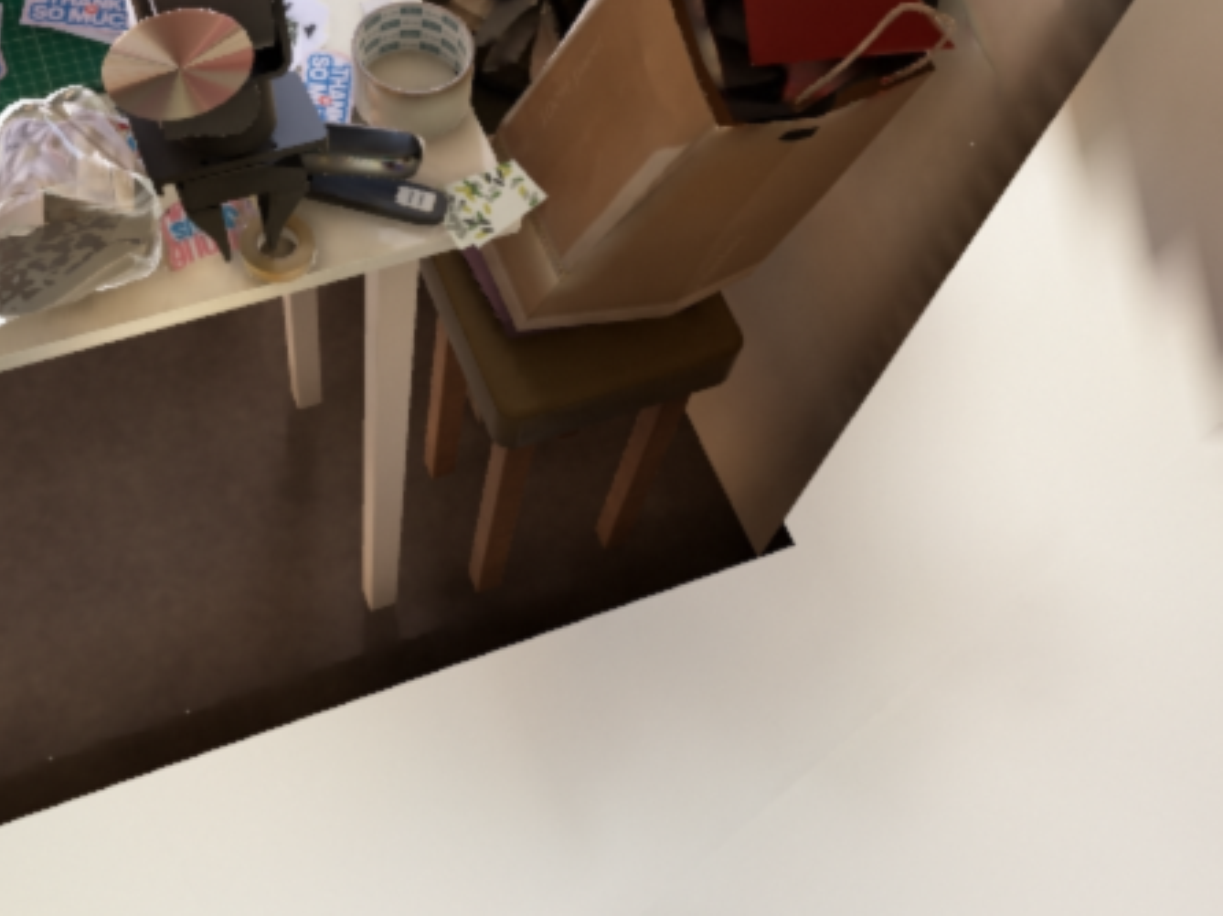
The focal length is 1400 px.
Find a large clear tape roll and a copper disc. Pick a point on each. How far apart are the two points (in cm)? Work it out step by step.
Large clear tape roll: at (442, 105), depth ≈ 92.4 cm
Copper disc: at (198, 45), depth ≈ 66.4 cm
Gap in the image plane ≈ 10.4 cm
Depth gap = 92.4 − 66.4 = 26.0 cm
Straight-line distance = √(gap in the image plane² + depth gap²) = √(10.4² + 26.0²) = 28.0 cm
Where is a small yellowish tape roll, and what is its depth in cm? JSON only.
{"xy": [267, 267], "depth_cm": 87.1}
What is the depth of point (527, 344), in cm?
123.5
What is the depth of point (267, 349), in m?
1.72
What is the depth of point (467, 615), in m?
1.59
